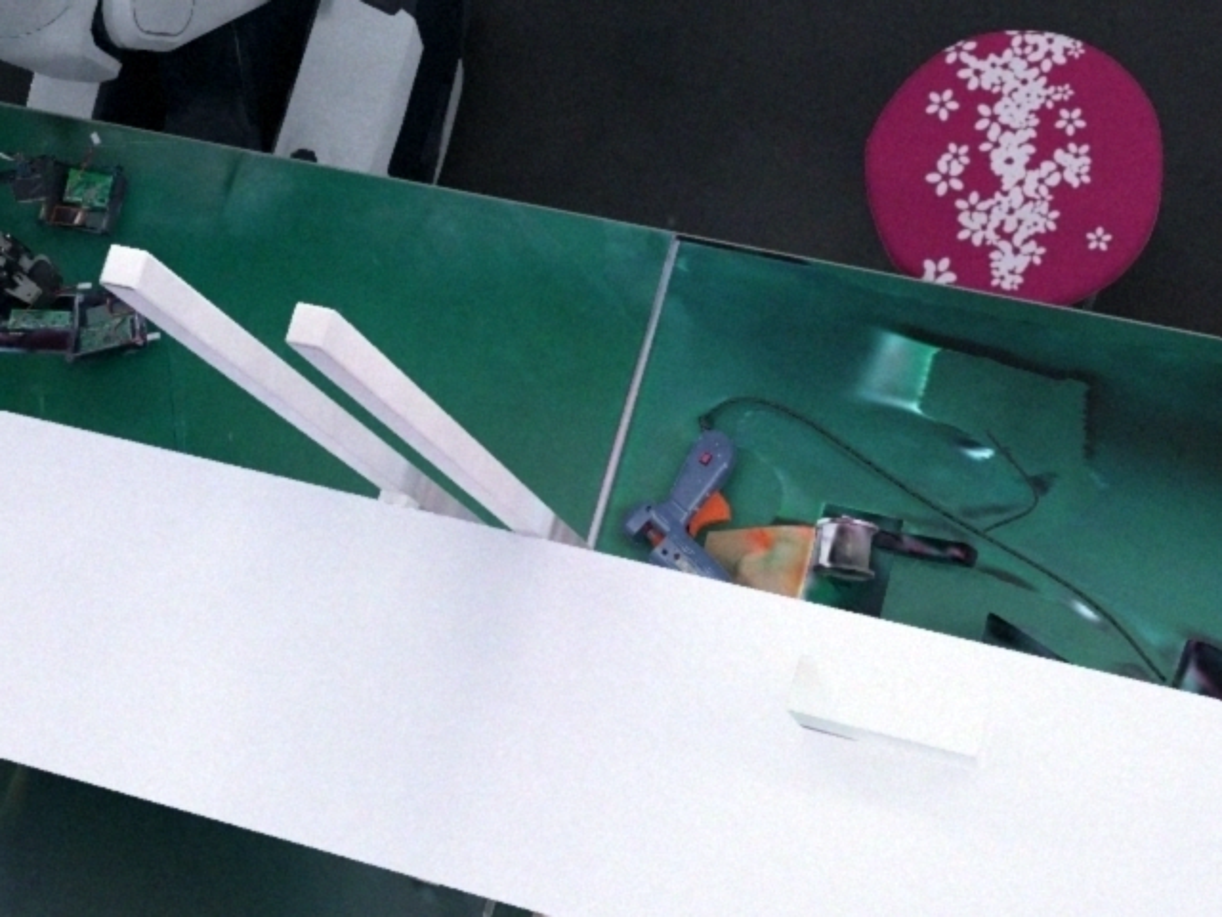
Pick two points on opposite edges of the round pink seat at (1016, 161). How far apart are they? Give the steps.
Physical size ≈ 37.8 cm
Edges: (870, 134), (1160, 189)
Apparent size = sqrt((1160 - 870)^2 + (189 - 134)^2) = 295 px
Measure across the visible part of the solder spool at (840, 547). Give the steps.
Physical size ≈ 5.4 cm
Edges: (821, 545), (870, 551)
Apparent size = sqrt((870 - 821)^2 + (551 - 545)^2) = 49 px
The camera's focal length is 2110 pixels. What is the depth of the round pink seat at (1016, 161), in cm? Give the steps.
Depth = focal length * physical size / apparent size = 2110 * 37.8 / 295 = 270.4 cm
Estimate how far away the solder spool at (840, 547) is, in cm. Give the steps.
Depth = focal length * physical size / apparent size = 2110 * 5.4 / 49 = 232.5 cm
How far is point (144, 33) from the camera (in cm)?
271.6
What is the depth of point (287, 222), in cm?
258.5
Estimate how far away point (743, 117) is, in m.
3.359
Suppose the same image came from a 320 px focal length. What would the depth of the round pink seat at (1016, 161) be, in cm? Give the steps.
Depth = focal length * physical size / apparent size = 320 * 37.8 / 295 = 41.0 cm
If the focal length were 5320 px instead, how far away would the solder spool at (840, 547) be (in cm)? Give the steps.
Depth = focal length * physical size / apparent size = 5320 * 5.4 / 49 = 586.3 cm
